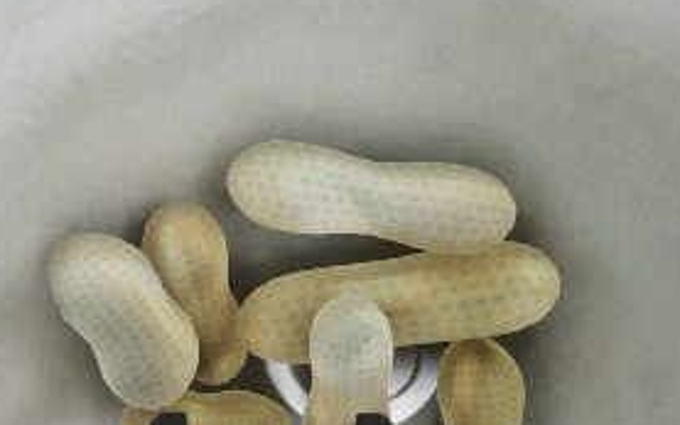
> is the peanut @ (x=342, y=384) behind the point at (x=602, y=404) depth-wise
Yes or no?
no
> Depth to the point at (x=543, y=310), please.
0.157 m
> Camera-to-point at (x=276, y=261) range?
0.166 m
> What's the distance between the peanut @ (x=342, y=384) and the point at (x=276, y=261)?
0.027 m
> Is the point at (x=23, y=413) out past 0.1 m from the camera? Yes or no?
yes
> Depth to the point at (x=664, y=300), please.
0.159 m
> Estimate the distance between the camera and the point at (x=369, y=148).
0.158 m
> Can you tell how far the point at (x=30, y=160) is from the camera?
0.138 m
